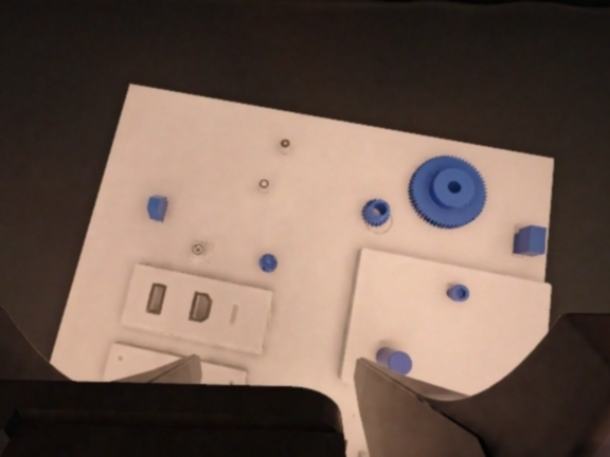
**Question:** The surface at column 372, row 396 or the surface at column 77, row 60: which one is nearer the camera?
**Answer:** surface at column 372, row 396

**Question:** The surface at column 407, row 391 or the surface at column 96, row 335: which one is nearer the camera?
**Answer:** surface at column 407, row 391

**Question:** Distance between the blue block @ column 532, row 239 and the surface at column 96, row 335 please
(in m) Number only.
**Answer:** 0.354

